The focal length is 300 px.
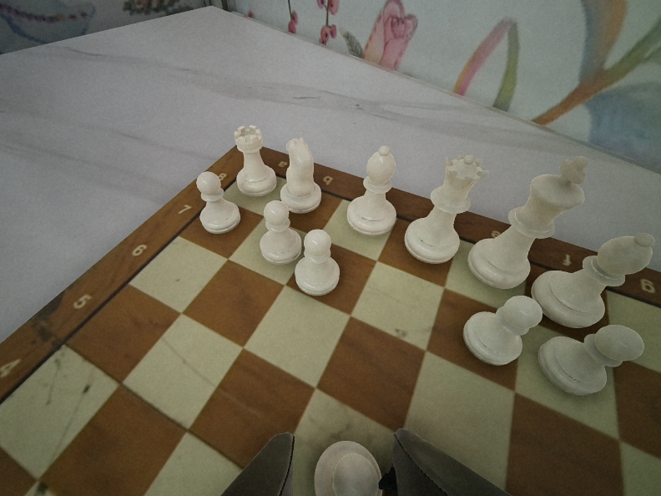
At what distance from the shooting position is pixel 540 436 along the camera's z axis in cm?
8.2

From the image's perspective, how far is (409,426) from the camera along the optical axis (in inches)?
3.22

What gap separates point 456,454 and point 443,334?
3.2cm

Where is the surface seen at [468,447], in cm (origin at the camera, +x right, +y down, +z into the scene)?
(3.5, 5.1, 8.0)

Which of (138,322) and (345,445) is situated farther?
(138,322)

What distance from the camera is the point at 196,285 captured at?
105 mm

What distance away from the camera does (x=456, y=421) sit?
8.3 centimetres

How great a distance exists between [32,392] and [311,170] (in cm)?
11.0

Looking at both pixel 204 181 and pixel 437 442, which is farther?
pixel 204 181

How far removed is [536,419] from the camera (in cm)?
8.5

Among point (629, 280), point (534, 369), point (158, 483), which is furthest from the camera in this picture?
point (629, 280)

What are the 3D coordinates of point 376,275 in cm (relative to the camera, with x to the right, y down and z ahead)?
(1.6, 1.0, 11.1)

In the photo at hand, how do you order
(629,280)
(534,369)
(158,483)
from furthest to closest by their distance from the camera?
1. (629,280)
2. (534,369)
3. (158,483)

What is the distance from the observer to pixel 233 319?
0.10 metres

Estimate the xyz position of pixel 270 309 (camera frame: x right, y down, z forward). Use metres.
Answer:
(-0.021, 0.021, 0.101)

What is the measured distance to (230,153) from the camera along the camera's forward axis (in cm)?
15.4

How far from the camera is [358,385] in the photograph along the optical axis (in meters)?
0.09

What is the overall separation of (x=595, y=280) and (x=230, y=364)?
109mm

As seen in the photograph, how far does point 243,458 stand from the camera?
7.5cm

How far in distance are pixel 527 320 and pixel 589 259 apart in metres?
0.04

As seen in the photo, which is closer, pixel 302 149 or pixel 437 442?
pixel 437 442

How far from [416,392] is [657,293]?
0.10m

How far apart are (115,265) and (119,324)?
26 mm
